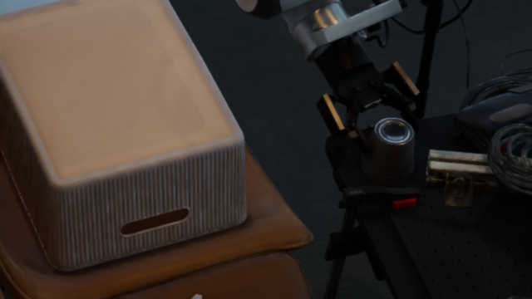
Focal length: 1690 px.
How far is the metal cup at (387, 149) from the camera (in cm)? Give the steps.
Real size ≈ 9.5 cm
Opposite edges: (386, 183), (388, 118)
Size in the image = √((388 - 386)² + (183 - 118)²) = 65 px
Depth = focal length × real size / size in the image = 1690 × 9.5 / 65 = 247.0 cm
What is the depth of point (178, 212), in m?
2.416
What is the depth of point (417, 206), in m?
2.416
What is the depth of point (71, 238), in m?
2.260
